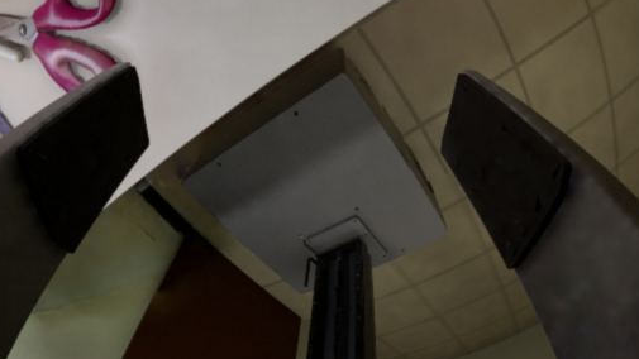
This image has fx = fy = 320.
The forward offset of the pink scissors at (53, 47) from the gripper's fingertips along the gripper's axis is 3.6 inches.
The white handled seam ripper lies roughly 8.7 inches from the fingertips.
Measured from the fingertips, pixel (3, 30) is 9.6 inches away.
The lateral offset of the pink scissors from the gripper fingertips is 6.2 inches to the left.
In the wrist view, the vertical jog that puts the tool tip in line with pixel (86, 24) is 0.6 inches up.
